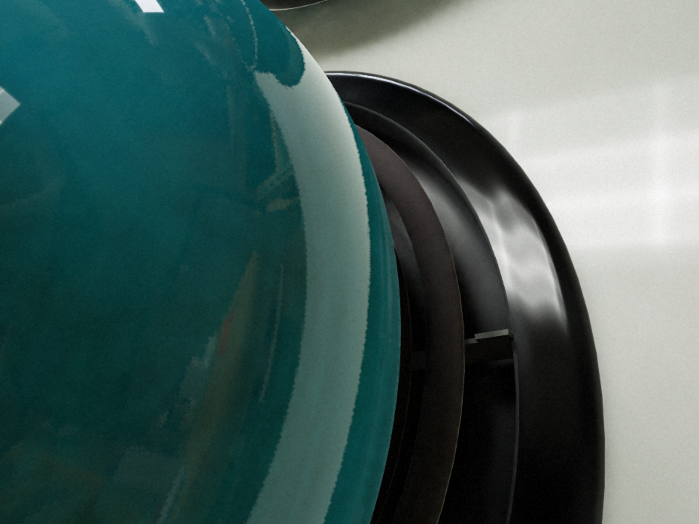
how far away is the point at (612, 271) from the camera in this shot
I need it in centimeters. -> 12.0
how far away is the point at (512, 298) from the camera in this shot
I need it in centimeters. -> 12.4
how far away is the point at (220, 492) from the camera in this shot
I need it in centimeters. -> 6.1
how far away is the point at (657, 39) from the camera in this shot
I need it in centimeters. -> 13.7
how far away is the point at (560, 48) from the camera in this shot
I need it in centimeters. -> 15.1
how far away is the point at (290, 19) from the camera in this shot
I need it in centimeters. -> 23.1
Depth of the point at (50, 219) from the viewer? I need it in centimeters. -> 5.7
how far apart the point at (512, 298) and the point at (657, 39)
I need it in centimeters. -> 7.1
